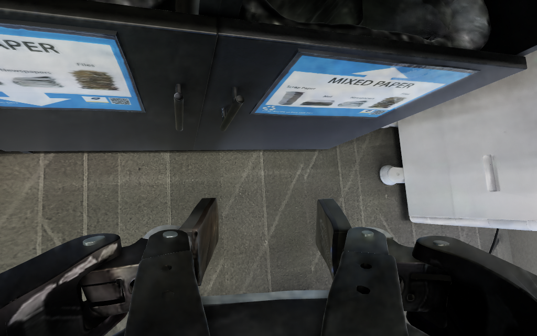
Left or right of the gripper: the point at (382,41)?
right
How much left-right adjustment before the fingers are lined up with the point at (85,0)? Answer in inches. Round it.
6 in to the left
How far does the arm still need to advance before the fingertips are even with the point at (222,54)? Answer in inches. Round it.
about 9 in
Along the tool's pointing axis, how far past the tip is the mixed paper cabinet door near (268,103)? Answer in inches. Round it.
about 15 in
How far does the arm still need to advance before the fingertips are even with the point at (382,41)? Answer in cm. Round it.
about 24 cm
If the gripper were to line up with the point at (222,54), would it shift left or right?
left
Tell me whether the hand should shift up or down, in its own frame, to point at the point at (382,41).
up
